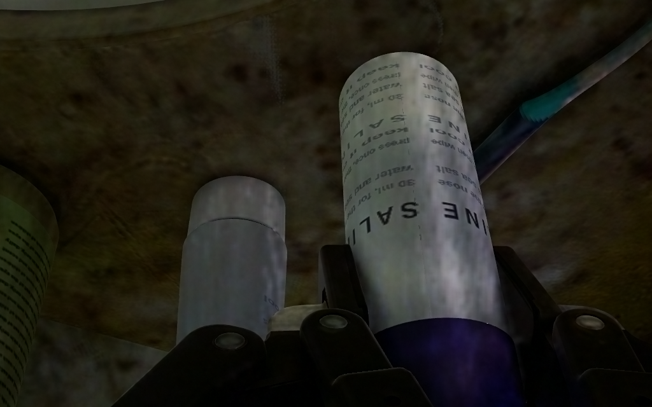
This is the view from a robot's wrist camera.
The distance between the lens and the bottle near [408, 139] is 16.8 centimeters.
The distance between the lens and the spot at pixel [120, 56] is 20.4 centimeters.
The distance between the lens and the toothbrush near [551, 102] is 21.4 centimeters.
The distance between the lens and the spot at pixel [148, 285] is 29.4 centimeters.
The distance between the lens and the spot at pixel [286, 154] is 23.8 centimeters.
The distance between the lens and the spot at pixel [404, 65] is 18.5 centimeters.
